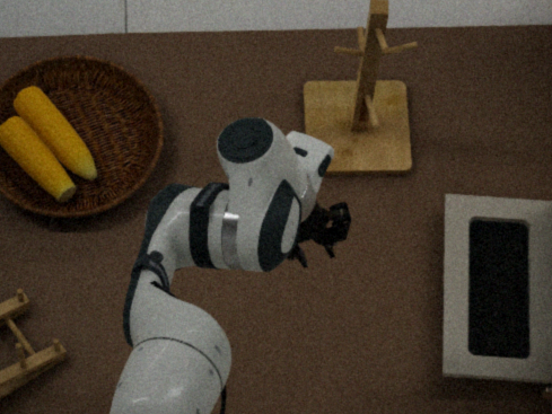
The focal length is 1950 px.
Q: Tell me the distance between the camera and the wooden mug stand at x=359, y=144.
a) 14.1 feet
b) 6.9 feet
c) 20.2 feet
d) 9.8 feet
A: d)
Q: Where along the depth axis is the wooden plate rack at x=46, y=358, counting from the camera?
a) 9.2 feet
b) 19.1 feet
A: a)
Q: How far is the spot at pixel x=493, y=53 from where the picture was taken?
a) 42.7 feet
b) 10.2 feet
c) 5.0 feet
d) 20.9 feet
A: b)
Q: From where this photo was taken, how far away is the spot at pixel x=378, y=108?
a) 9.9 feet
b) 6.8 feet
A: a)
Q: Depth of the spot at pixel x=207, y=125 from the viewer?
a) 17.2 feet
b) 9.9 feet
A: b)
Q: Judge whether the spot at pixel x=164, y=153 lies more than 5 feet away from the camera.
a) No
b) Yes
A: b)
